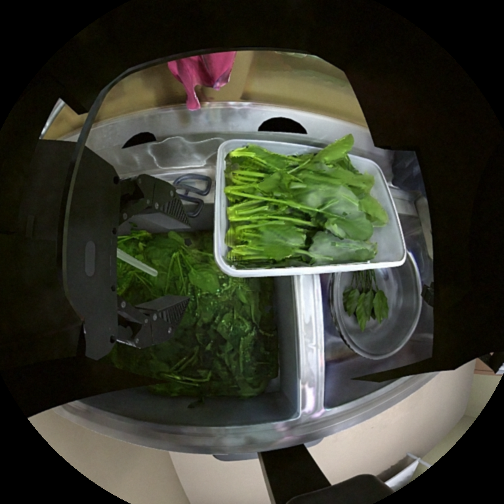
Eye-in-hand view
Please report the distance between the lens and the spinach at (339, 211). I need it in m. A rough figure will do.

0.25 metres.

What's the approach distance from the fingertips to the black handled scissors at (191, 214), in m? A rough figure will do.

0.11 metres.

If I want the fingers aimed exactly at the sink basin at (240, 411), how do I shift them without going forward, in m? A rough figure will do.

Right 0.05 metres, down 0.30 metres.

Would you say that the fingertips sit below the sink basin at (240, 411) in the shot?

No.

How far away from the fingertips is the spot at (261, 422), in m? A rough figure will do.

0.31 metres.

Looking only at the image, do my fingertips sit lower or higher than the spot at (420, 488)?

Higher.

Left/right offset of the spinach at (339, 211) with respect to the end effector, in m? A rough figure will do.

Right 0.20 metres.

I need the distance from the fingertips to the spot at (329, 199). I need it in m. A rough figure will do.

0.21 metres.

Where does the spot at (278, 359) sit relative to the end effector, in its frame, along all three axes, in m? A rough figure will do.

Right 0.13 metres, down 0.23 metres, forward 0.22 metres.

